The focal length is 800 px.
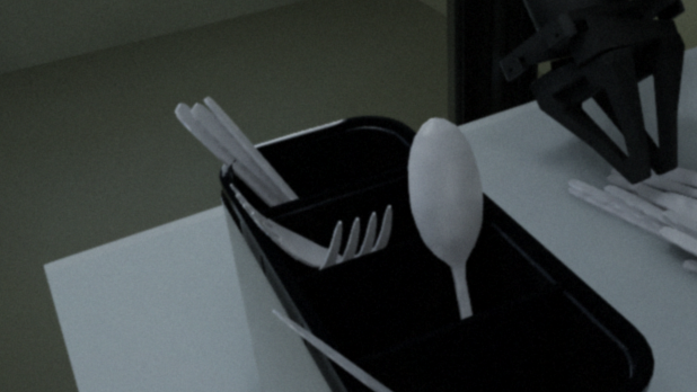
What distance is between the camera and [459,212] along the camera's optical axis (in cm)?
27.5

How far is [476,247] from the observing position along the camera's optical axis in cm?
29.3

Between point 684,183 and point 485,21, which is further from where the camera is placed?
point 485,21

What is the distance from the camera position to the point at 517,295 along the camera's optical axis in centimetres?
28.8

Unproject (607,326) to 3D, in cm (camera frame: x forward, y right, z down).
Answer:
(24.0, 7.7, 3.9)

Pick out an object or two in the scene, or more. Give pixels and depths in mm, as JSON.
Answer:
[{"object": "plastic fork", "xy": [290, 242], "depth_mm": 300}, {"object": "white fork", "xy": [380, 241], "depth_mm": 275}, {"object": "white spoon", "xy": [440, 148], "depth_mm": 269}, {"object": "white plastic utensil", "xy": [181, 110], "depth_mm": 317}]

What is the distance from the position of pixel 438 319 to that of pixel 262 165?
9.6 cm

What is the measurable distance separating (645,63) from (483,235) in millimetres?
255

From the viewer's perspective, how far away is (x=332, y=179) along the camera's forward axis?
0.36 meters

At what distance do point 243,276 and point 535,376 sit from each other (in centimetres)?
12.5

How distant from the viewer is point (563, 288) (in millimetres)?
254

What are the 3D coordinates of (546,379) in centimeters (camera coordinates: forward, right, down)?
(27.5, 6.8, 6.3)

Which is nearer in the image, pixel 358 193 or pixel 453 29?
pixel 358 193

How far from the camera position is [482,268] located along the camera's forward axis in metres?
0.30

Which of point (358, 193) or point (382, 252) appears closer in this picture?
point (382, 252)

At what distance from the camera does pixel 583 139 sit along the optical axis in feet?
1.64

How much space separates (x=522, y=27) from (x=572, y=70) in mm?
485

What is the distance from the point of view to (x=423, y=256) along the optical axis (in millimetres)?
284
